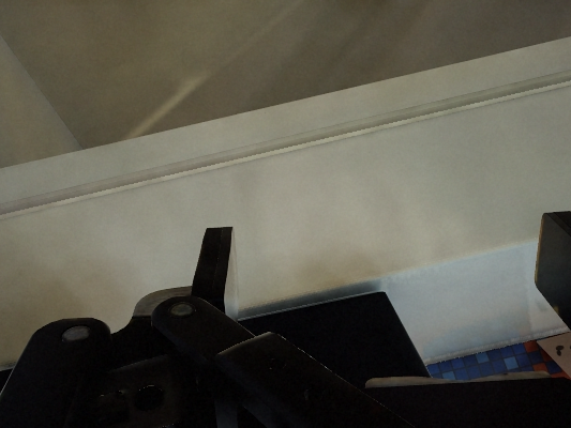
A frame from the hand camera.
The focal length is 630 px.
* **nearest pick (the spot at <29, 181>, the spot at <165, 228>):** The spot at <165, 228>.
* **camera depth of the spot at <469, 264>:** 0.232m.
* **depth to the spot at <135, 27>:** 0.601m.
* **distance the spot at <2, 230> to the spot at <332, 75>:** 0.522m.
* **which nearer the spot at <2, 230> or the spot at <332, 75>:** The spot at <2, 230>.
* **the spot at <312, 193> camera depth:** 0.244m.
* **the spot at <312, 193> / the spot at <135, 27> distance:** 0.425m.
